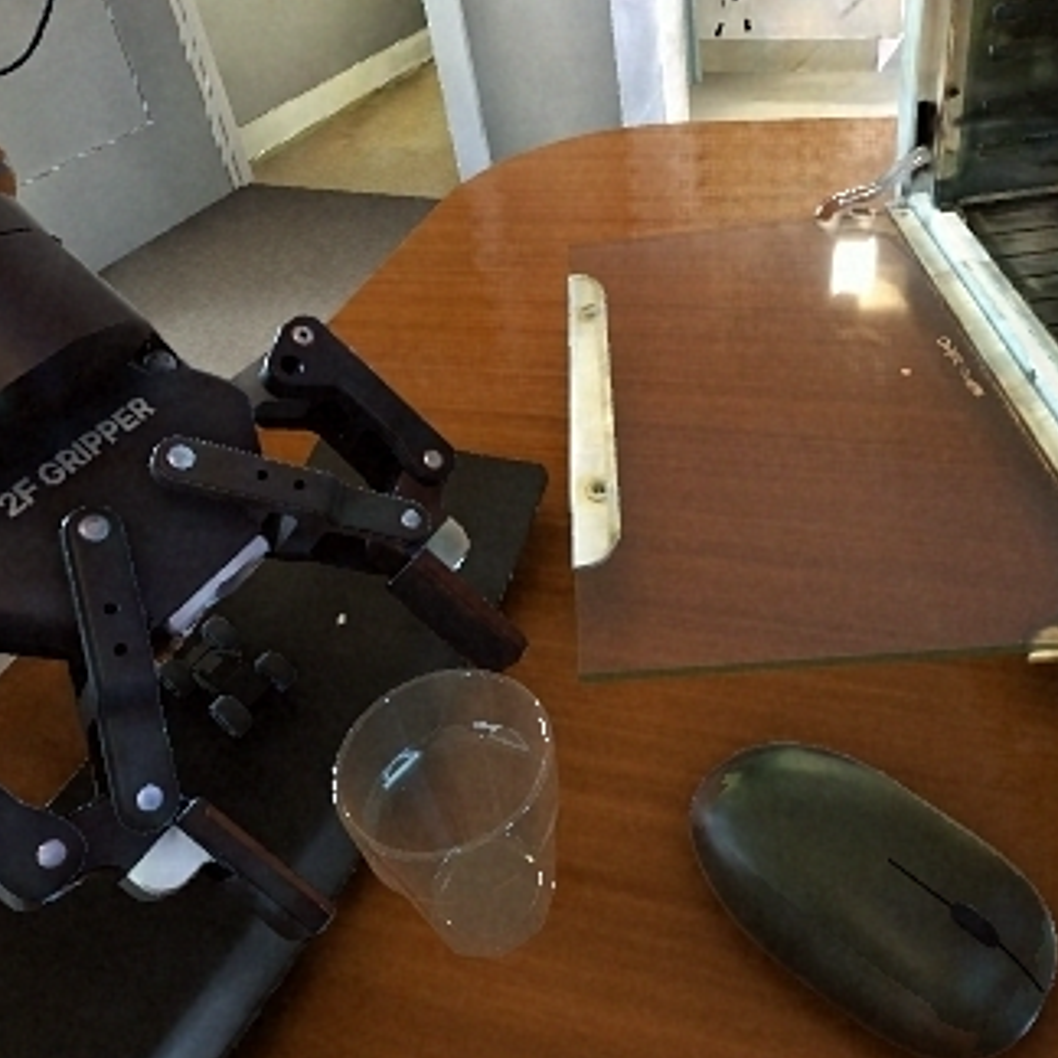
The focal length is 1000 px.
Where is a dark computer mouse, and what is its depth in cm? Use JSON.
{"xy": [866, 853], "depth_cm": 23.5}
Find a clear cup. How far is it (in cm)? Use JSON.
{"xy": [471, 850], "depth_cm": 21.2}
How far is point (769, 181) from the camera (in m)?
0.617
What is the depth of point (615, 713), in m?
0.310
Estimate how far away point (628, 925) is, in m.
0.257
